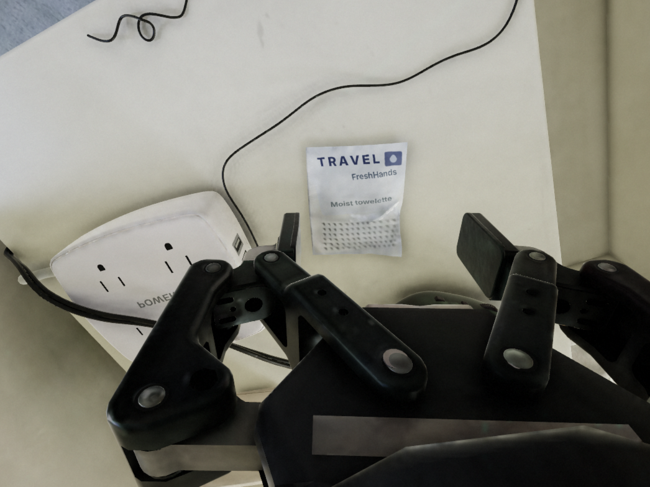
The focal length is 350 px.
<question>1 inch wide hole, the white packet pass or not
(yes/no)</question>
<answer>no</answer>
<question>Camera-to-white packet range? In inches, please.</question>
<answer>The white packet is at a depth of 8.7 inches.</answer>
